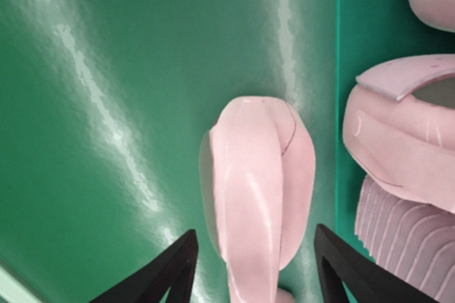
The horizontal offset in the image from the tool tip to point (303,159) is 2.3 cm to the right.
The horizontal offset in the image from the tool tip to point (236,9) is 1.3 cm to the left.
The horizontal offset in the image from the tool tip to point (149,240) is 11.9 cm to the left.
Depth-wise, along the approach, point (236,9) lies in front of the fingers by 10.4 cm.
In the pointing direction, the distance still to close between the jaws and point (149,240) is 10.0 cm.
